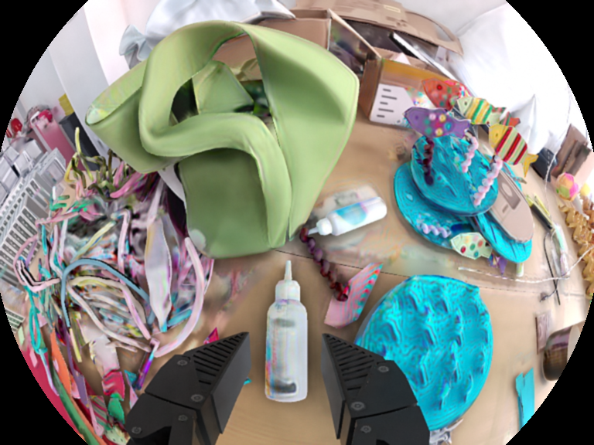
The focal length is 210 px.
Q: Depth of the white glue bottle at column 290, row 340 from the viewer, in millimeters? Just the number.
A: 130
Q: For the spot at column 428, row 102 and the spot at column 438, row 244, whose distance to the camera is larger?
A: spot at column 428, row 102
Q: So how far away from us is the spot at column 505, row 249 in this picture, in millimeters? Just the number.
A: 165
